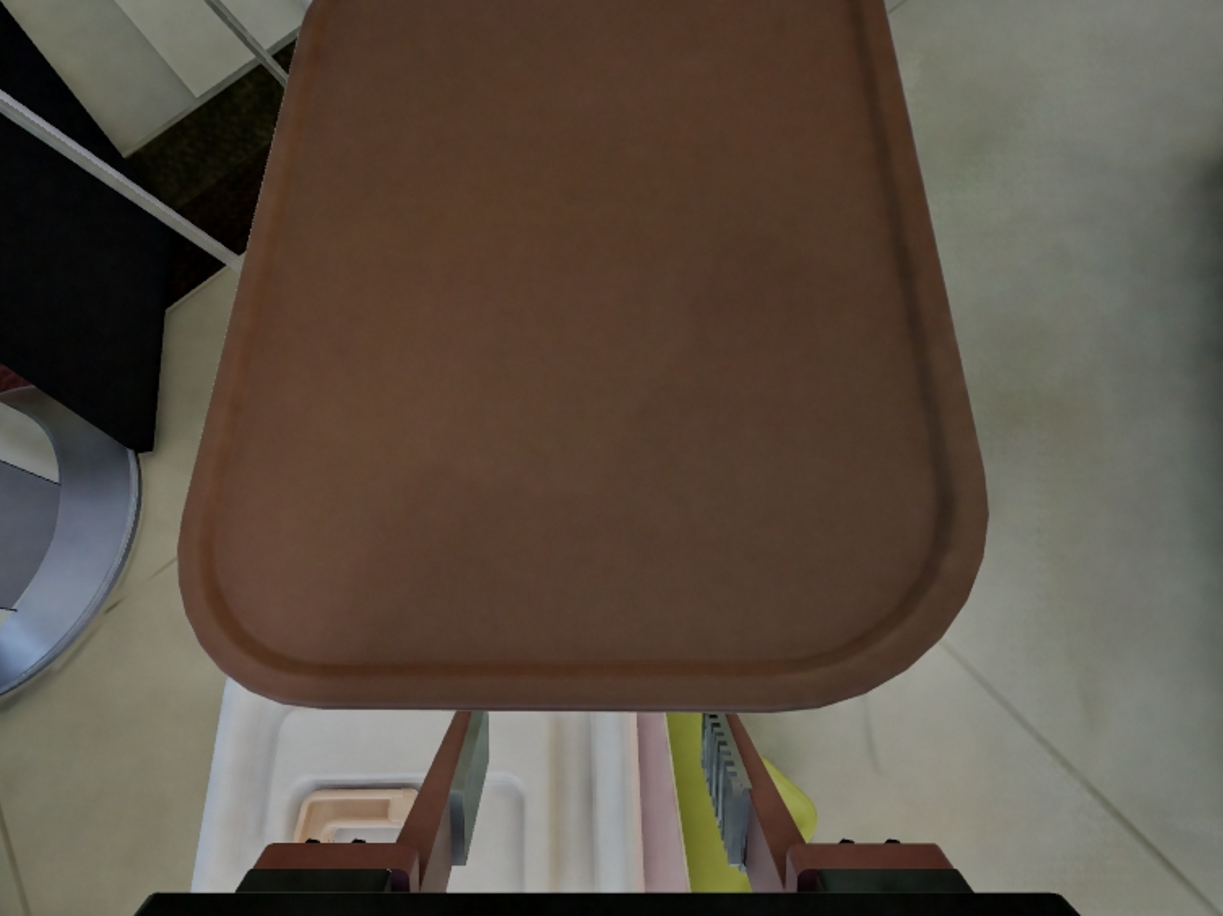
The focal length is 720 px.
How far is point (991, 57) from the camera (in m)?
0.814
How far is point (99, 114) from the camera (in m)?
0.869
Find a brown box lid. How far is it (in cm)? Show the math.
Pixel: (643, 317)
Edges: (222, 346), (958, 346)
Span in pixels = 958 - 222 = 736 px
Real span ~ 17.4 cm
Depth = focal length * real span / span in pixels = 720 * 17.4 / 736 = 17.0 cm
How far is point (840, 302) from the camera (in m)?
0.156
